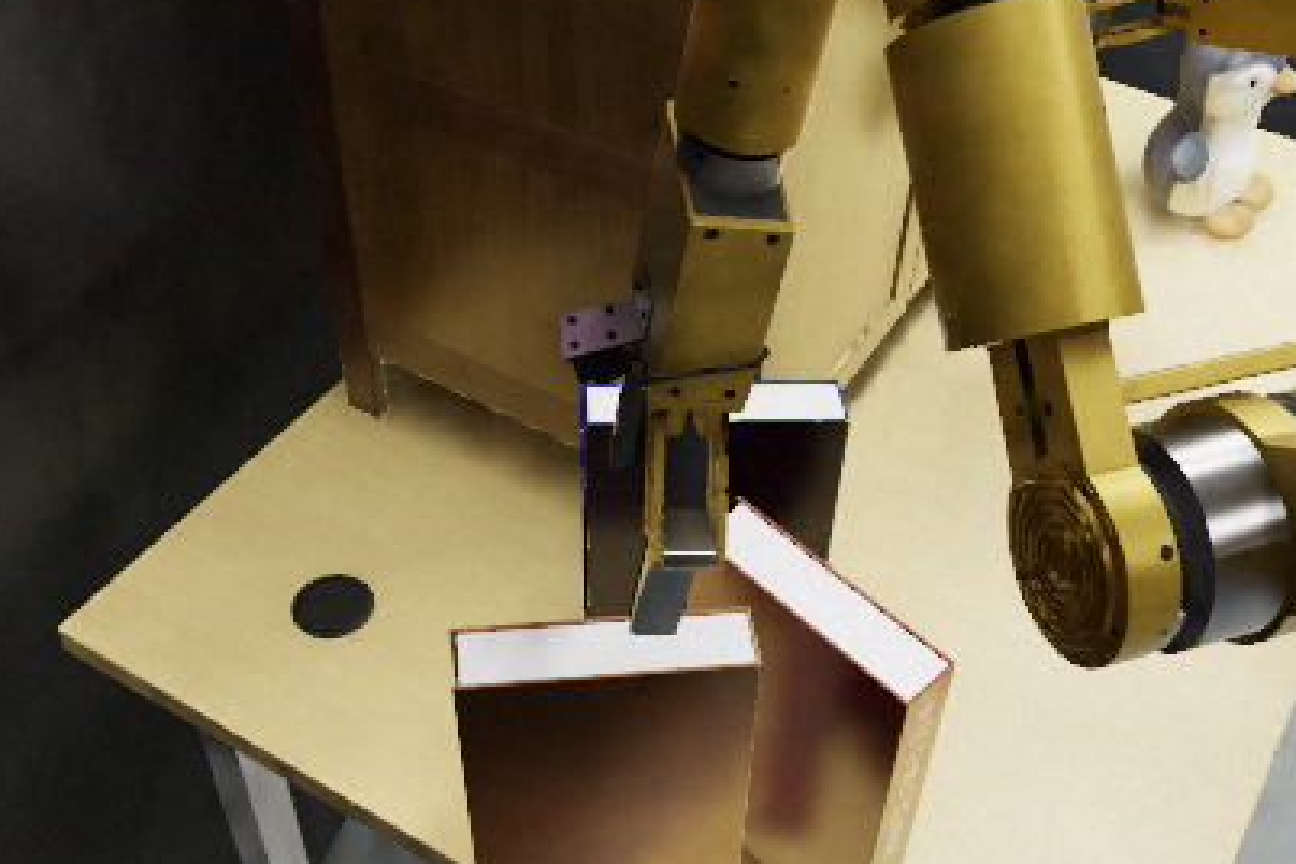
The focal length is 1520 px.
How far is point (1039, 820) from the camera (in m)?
1.018
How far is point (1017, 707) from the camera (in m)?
1.082
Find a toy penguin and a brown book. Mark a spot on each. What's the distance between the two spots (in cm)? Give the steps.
Toy penguin: at (1204, 169), depth ~ 141.4 cm
Brown book: at (565, 823), depth ~ 86.6 cm
Offset in the image plane ~ 72.4 cm
Depth offset = 141.4 - 86.6 = 54.8 cm
Straight-line distance = sqrt(offset in the image plane**2 + depth offset**2) = sqrt(72.4**2 + 54.8**2) = 90.8 cm
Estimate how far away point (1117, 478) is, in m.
0.481
